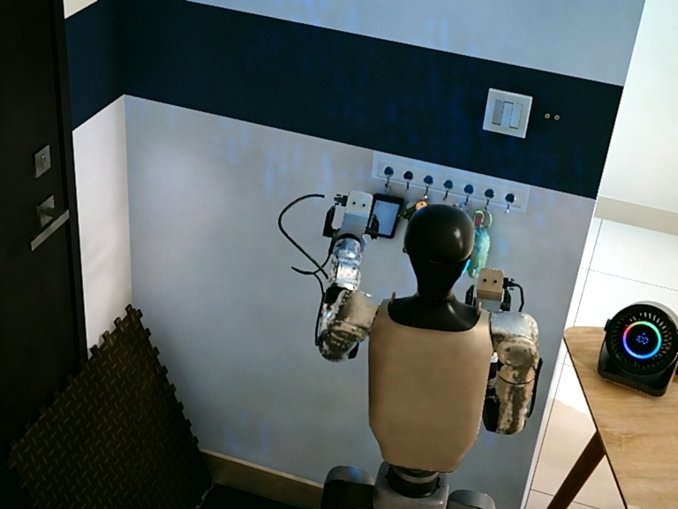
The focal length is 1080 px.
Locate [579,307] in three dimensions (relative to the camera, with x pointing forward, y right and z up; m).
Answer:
(3.801, 0.845, -0.185)

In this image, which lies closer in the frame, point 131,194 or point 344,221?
point 344,221

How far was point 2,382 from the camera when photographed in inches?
87.97

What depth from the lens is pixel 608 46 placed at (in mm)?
2022

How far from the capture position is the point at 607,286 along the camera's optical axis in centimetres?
392.3

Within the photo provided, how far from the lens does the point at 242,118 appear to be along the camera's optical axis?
236.3cm

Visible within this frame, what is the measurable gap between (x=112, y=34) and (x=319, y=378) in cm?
95.7

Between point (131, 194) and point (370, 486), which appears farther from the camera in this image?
point (131, 194)

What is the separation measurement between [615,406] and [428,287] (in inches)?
25.26

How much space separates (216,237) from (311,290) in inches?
10.07

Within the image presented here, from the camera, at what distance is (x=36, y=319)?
2311 millimetres

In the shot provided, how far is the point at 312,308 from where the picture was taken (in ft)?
8.418

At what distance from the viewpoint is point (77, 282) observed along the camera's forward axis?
2431mm

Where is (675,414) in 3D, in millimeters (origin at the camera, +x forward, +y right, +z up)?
(2174, 677, -320)

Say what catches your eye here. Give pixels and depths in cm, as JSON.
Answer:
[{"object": "dark grey cylinder", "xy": [625, 353], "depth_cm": 218.3}]

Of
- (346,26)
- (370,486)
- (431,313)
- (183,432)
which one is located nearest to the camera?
(431,313)

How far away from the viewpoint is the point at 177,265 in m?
2.634

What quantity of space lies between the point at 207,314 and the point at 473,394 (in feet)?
3.406
